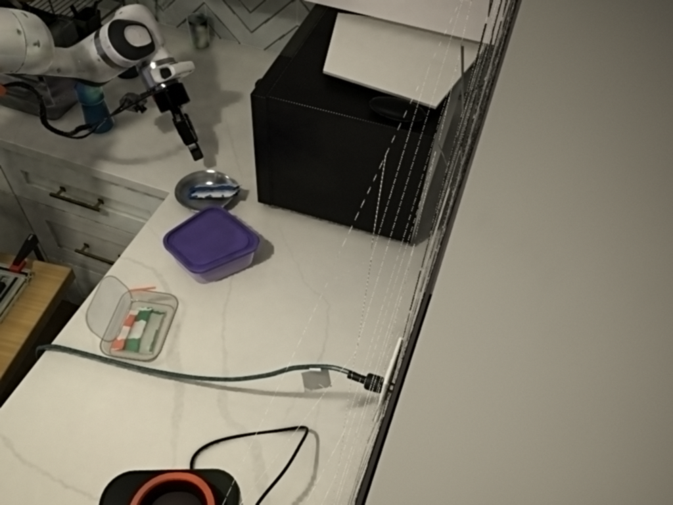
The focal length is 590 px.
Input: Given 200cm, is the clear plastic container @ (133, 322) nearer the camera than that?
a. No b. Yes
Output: b. Yes
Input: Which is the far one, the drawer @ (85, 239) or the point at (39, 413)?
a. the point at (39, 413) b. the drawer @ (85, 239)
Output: b. the drawer @ (85, 239)
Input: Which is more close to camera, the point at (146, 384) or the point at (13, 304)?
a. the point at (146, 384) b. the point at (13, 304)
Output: a. the point at (146, 384)
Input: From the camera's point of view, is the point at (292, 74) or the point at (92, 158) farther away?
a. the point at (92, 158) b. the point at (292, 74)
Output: a. the point at (92, 158)
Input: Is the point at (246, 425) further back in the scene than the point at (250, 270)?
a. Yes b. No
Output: b. No
